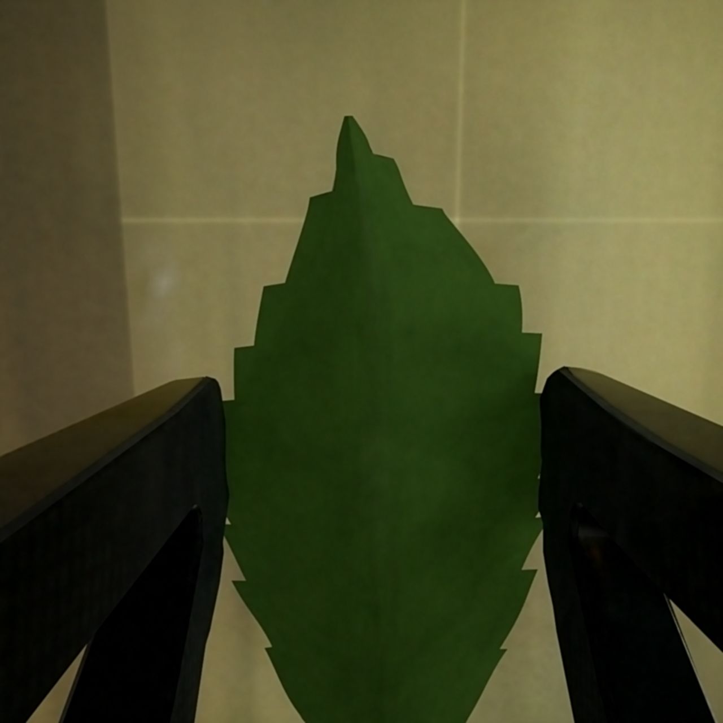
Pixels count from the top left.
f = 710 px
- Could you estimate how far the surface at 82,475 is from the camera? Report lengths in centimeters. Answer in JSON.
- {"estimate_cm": 4.1}
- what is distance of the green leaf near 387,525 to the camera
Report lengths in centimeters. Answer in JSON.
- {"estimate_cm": 7.1}
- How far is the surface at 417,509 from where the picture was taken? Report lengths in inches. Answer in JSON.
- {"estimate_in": 2.8}
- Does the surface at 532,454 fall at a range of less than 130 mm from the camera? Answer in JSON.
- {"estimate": true}
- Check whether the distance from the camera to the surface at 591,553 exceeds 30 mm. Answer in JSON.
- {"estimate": true}
